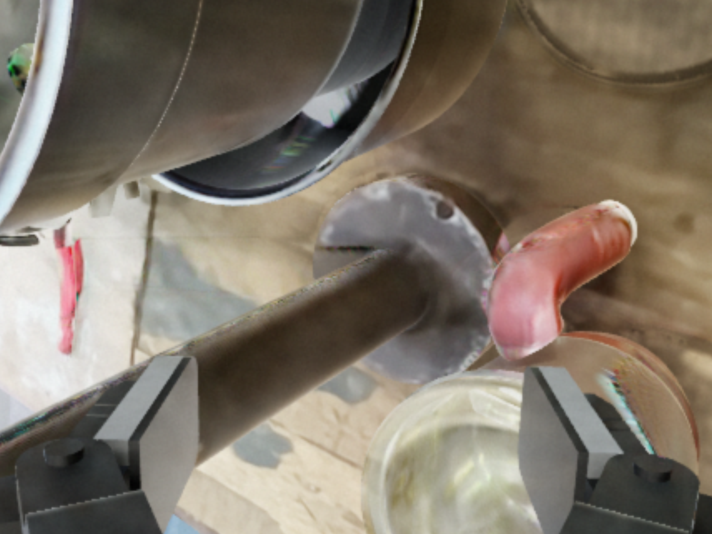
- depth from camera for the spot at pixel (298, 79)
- 7.6 inches.
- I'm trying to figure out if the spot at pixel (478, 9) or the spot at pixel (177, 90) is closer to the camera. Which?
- The spot at pixel (177, 90).
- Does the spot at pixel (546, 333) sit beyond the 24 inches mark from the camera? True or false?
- False.
